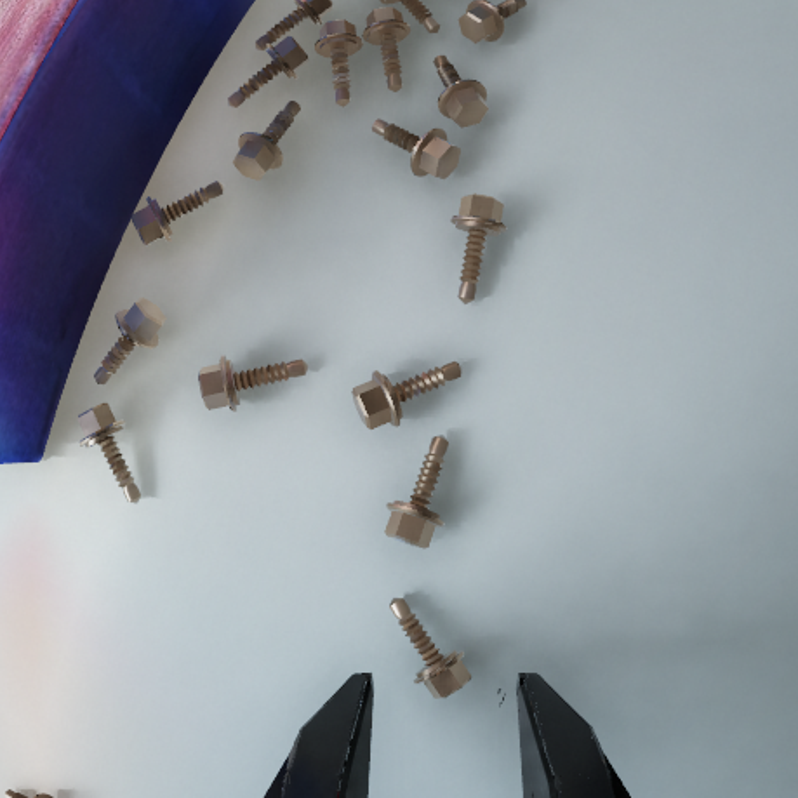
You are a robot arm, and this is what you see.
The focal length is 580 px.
1. Hey, is point (206,4) within 20 cm of your fingertips right now?
a) No
b) Yes
b) Yes
2. would 20 cm of forward travel leave the gripper short of point (348,25)
a) No
b) Yes
a) No
3. What left-right shift would put the TCP in line with point (426,658)?
left by 0.3 cm
4. In the wrist camera image, what side-to-side and up-down translation aligns the tool tip with point (348,25)?
a) right by 2.2 cm and down by 11.4 cm
b) right by 2.2 cm and up by 11.4 cm
c) left by 2.2 cm and up by 11.4 cm
d) left by 2.2 cm and down by 11.4 cm
c) left by 2.2 cm and up by 11.4 cm
5. Along the approach direction, how far must the gripper still advance to reach point (426,658)?
0.5 cm
